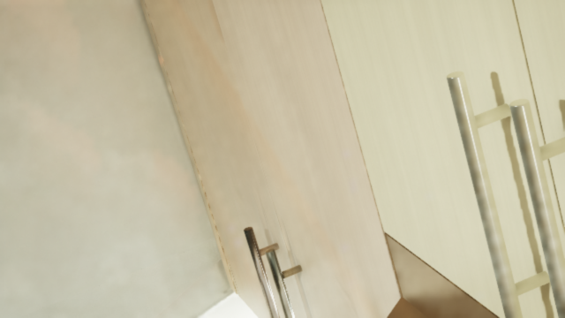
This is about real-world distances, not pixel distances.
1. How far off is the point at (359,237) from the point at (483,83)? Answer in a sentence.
The point at (359,237) lies at a distance from the point at (483,83) of about 0.46 metres.
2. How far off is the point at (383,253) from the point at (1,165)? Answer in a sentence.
The point at (383,253) lies at a distance from the point at (1,165) of about 0.88 metres.
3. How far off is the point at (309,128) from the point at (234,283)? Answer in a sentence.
The point at (309,128) lies at a distance from the point at (234,283) of about 0.80 metres.
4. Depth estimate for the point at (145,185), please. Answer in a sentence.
The picture puts the point at (145,185) at a depth of 2.15 metres.
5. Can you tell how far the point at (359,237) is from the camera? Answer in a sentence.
The point at (359,237) lies at roughly 1.41 metres from the camera.
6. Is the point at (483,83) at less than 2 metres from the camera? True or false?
true
